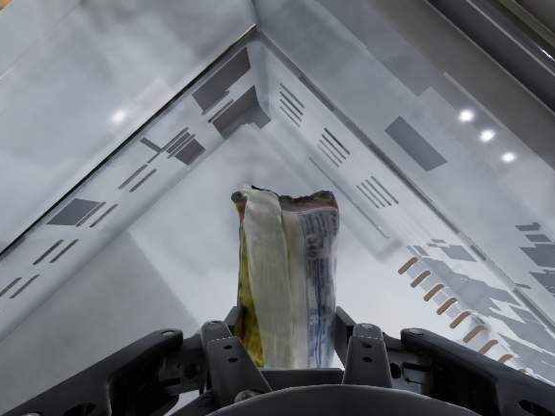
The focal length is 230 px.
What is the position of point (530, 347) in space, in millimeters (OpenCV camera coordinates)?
(185, 102, 167)

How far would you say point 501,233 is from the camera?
0.118 meters

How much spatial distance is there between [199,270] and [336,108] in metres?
0.180

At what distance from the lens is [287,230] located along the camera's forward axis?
118 mm

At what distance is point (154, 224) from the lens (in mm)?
222

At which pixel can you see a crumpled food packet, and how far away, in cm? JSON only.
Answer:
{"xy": [290, 229], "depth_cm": 11.8}

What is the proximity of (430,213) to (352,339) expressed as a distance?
0.351 ft

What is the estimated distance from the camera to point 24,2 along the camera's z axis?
10.7 cm

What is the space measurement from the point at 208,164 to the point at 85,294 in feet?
0.573

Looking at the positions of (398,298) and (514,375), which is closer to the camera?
(514,375)

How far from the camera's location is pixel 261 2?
136 mm

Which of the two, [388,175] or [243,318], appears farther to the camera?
[388,175]

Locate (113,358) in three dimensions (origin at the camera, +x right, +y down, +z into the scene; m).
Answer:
(-0.054, 0.050, 0.074)

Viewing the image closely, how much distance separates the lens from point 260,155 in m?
0.224

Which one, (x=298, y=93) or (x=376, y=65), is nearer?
(x=376, y=65)

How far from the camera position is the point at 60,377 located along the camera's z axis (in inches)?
8.34

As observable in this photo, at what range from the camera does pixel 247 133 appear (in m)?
0.227

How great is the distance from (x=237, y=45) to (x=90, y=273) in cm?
24.5
